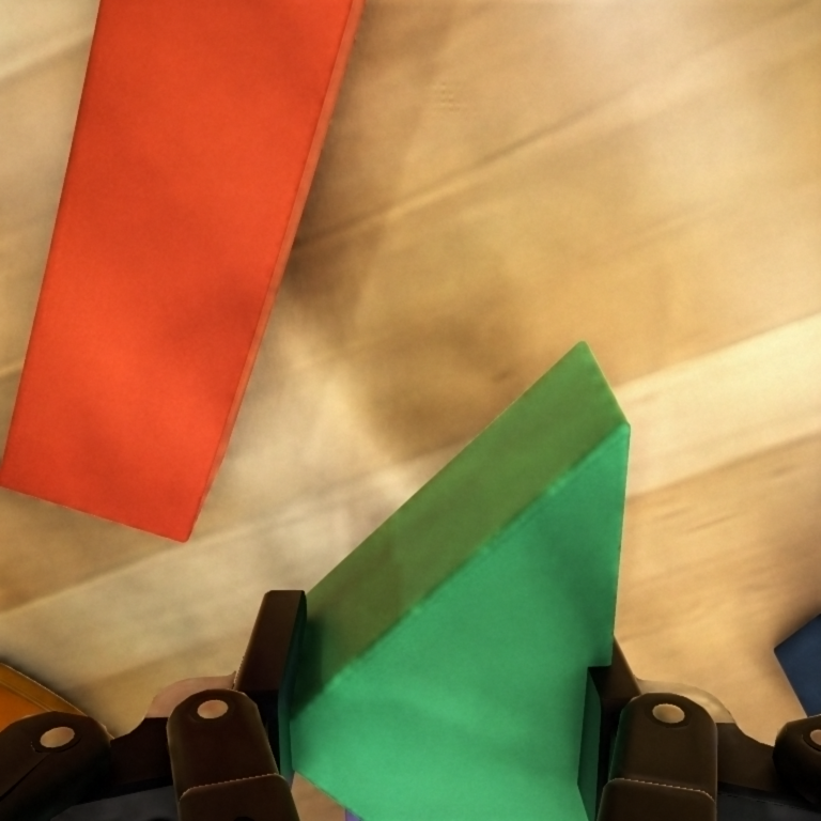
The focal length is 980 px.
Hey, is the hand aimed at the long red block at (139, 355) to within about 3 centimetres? no
